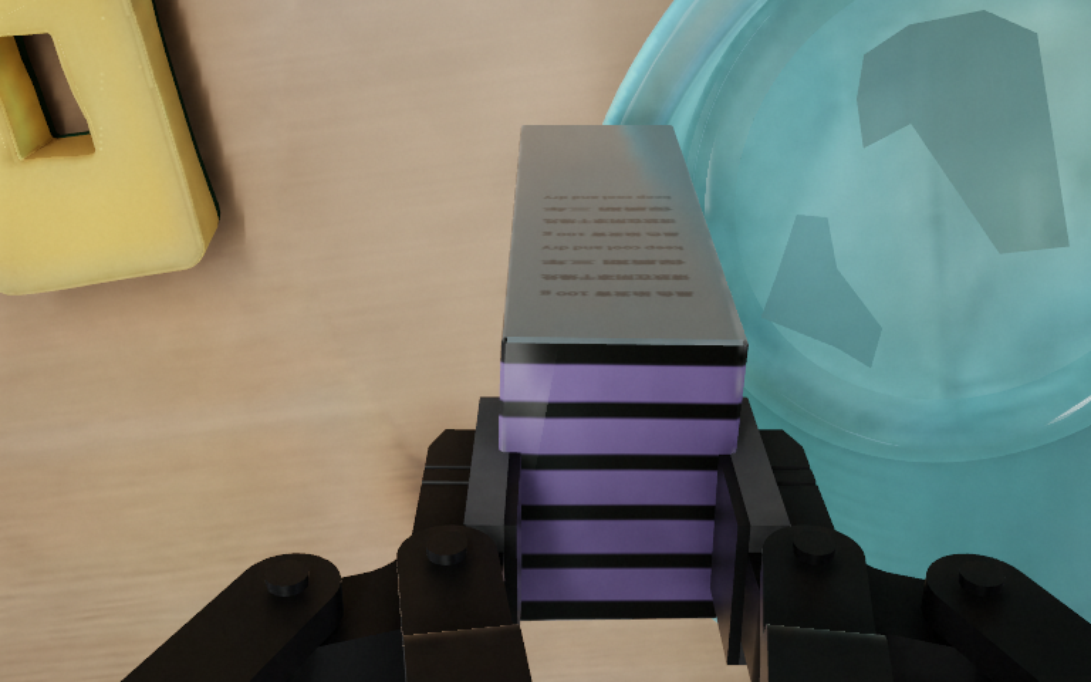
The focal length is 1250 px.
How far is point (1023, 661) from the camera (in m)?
0.13
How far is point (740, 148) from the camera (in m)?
0.36
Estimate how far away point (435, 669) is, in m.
0.12
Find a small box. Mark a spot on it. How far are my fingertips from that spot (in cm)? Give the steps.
Where the fingertips would meet: pixel (613, 472), depth ≈ 18.8 cm
Small box: pixel (668, 350), depth ≈ 16.5 cm
Ahead = object depth - fingertip depth = 16.5 - 18.8 = -2.3 cm
Right of the fingertips ≈ 0.6 cm
Down from the fingertips ≈ -1.9 cm
Distance = √(ahead² + right² + down²) = √((-2.3)² + 0.6² + (-1.9)²) = 3.0 cm
